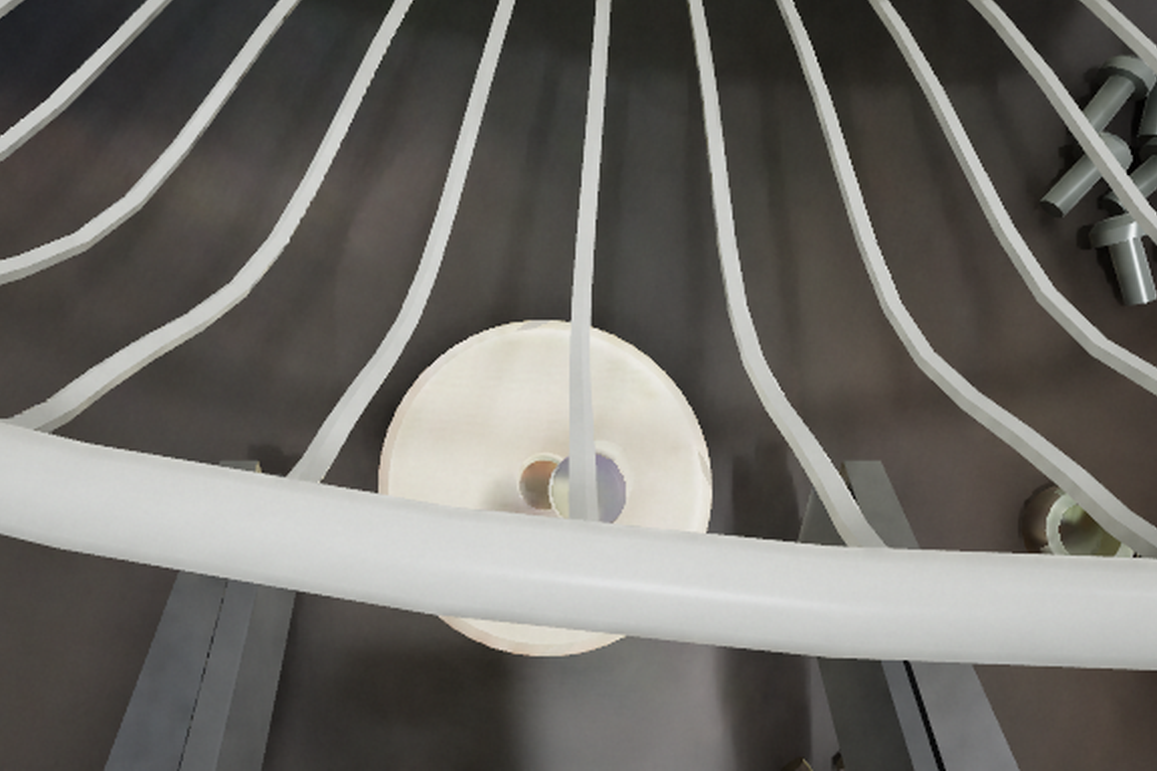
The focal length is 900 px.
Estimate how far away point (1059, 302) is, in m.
0.075
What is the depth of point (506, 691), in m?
0.117
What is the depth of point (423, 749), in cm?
11.5
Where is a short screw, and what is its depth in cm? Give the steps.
Pixel: (1133, 282)
Edge pixels: (1114, 217), (1131, 305)
Size in the image = √((1131 − 1114)² + (305 − 217)²) = 90 px
True size ≈ 1.3 cm
Distance from the camera = focal length × true size / size in the image = 900 × 1.3 / 90 = 13.0 cm
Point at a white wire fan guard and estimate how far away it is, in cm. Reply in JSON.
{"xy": [121, 488], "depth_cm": 3.1}
